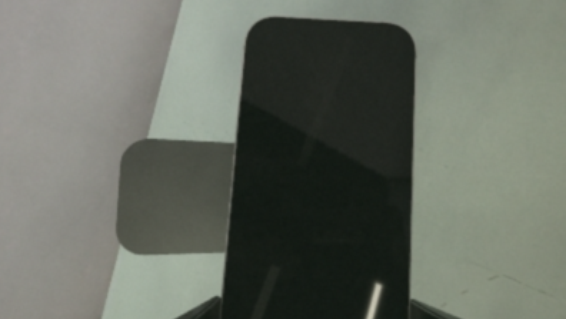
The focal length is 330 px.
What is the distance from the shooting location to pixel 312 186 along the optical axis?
5.00 inches

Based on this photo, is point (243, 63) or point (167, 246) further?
point (167, 246)

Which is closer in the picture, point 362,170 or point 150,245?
point 362,170

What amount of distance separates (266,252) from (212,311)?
0.088 feet

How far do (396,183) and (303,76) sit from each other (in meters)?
0.056

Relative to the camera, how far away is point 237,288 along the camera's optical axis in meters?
0.125

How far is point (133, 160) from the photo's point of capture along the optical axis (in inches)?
7.55

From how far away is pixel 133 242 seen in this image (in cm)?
18.9

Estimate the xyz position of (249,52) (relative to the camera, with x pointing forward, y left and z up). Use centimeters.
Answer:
(13.4, 1.3, 4.4)

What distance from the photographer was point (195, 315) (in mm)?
100

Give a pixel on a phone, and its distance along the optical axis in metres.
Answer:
(335, 169), 0.127 metres

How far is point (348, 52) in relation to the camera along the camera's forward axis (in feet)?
0.432

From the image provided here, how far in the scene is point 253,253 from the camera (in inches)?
4.95

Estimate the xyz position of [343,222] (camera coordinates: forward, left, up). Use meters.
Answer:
(0.125, -0.023, -0.024)

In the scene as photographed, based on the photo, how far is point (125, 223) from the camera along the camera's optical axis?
18.9cm
